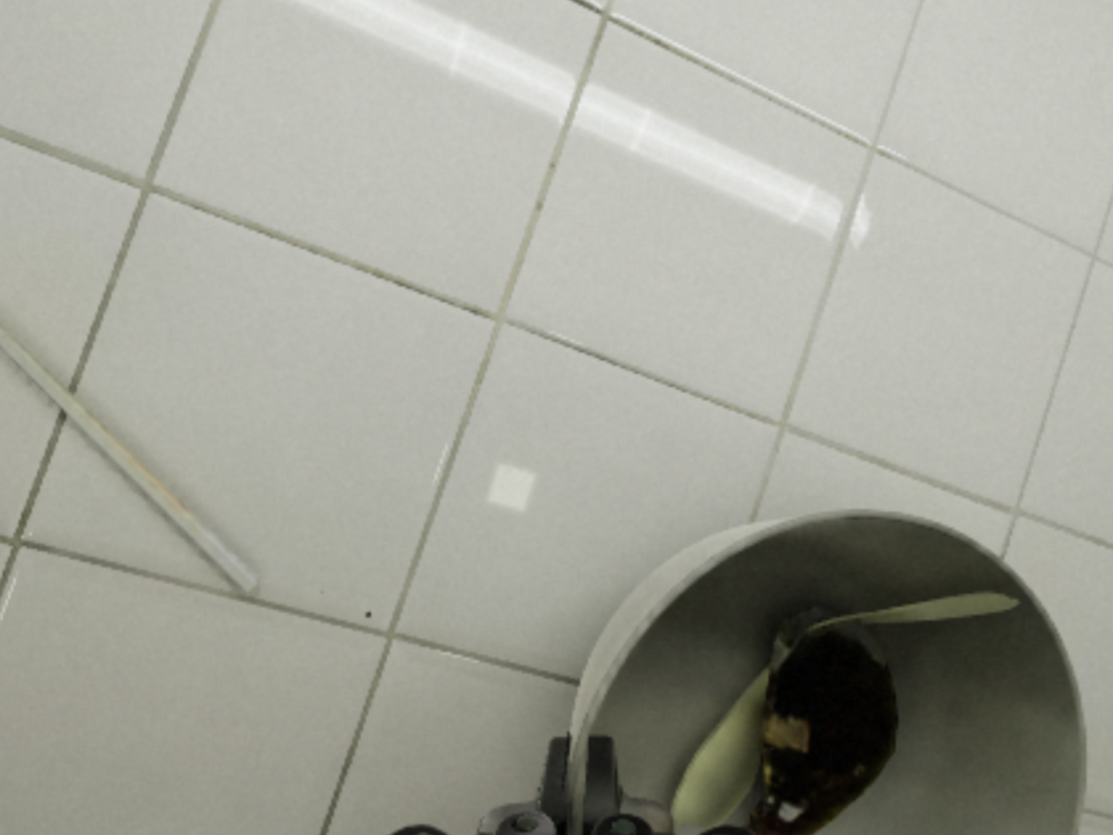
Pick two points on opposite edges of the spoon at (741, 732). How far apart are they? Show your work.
True size ≈ 5.1 cm
Endpoints: (696, 824), (768, 680)
Size in pixels = sqrt((768 - 696)^2 + (824 - 680)^2) = 161 px
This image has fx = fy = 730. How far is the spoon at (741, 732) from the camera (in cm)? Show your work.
Distance from the camera = focal length * true size / size in pixels = 730 * 5.1 / 161 = 23.1 cm
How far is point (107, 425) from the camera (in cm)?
21.8
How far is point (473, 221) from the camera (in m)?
0.242
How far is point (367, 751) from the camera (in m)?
0.239
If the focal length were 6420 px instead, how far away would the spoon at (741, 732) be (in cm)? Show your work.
Distance from the camera = focal length * true size / size in pixels = 6420 * 5.1 / 161 = 203.4 cm
